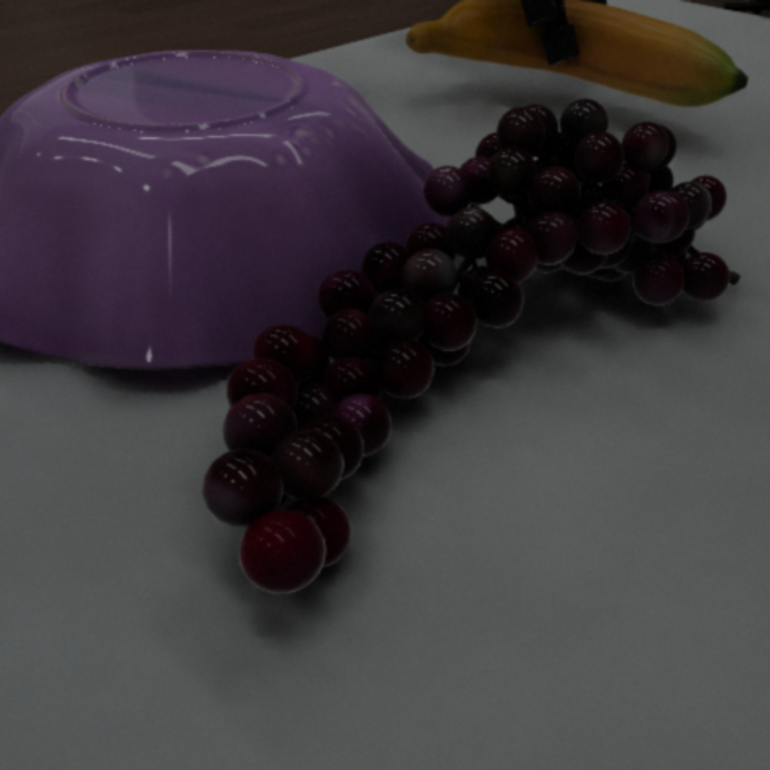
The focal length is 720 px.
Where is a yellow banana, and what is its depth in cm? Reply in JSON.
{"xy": [696, 70], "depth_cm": 39.7}
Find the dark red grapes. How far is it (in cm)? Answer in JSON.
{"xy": [581, 227], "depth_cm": 24.8}
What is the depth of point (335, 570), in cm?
18.9
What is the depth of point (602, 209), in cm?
24.4
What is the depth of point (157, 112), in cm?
26.4
